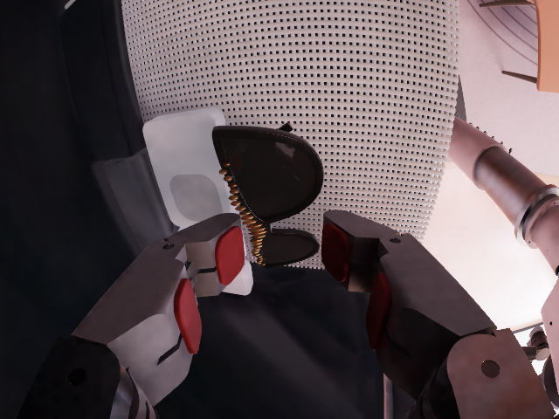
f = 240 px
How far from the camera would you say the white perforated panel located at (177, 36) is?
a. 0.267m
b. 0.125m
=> b
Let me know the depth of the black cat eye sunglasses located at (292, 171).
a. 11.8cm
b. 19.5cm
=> a
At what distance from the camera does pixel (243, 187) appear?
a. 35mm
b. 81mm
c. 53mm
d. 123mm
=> d
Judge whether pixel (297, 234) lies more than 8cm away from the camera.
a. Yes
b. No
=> a
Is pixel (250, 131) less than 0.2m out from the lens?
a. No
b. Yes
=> b
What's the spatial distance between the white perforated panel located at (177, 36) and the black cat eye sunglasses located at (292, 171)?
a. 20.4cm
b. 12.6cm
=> b
